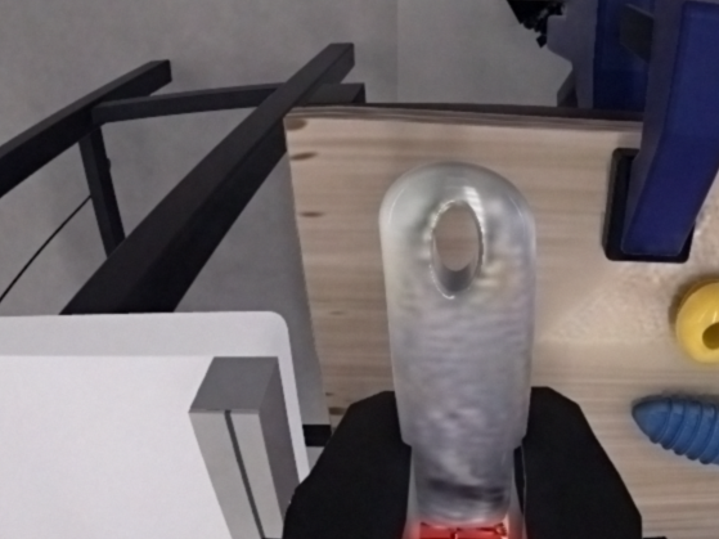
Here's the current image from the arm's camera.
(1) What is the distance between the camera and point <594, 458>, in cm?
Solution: 9.3
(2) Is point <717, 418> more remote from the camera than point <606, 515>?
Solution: yes
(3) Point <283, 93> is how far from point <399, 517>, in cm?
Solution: 60.1
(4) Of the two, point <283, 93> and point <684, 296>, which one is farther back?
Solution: point <283, 93>
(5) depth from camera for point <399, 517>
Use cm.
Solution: 8.6
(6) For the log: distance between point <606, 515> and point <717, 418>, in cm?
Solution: 14.6
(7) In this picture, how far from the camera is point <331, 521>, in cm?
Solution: 8.7
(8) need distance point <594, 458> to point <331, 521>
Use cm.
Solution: 4.1
